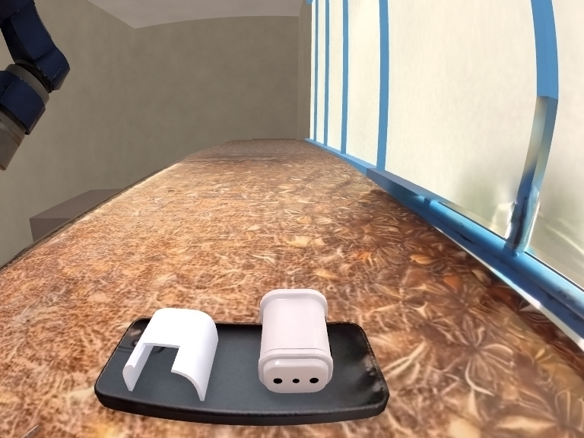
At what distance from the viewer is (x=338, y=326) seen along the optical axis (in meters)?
0.20

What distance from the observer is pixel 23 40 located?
0.488 ft

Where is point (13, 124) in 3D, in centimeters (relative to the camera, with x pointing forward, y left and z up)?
(17.3, 24.5, 8.3)

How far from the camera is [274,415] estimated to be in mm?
128

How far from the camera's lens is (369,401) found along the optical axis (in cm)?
13.4

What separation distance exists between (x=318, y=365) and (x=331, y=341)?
55 millimetres

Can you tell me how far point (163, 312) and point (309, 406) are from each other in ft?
0.34

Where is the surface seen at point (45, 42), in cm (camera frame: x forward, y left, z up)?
(17.3, 22.5, 16.1)

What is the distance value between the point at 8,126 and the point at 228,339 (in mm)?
261

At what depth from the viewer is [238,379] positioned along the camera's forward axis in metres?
0.15

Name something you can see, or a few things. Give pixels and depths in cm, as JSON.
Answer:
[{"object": "white curved plastic cover", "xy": [185, 328], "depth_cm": 15.7}]

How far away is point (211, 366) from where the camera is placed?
158 mm

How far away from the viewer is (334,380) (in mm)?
151

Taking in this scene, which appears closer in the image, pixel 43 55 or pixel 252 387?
pixel 252 387

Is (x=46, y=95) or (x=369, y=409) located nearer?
(x=369, y=409)

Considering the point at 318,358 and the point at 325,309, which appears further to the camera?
the point at 325,309

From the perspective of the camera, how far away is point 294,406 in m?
0.13
